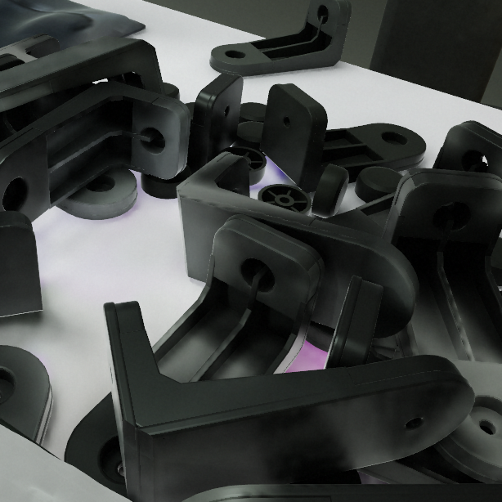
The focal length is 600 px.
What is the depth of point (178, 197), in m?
0.209
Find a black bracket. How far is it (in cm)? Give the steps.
Location: (403, 417)
Edge pixels: (114, 410), (447, 359)
Size in the image = sqrt((447 - 114)**2 + (410 - 359)**2) = 337 px
Actual size ~ 7.8 cm
Depth = focal length * actual size / size in the image = 600 * 7.8 / 337 = 13.9 cm
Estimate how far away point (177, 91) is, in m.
0.333
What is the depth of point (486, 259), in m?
0.205
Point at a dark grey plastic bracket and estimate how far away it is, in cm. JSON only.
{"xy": [239, 59], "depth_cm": 37.6}
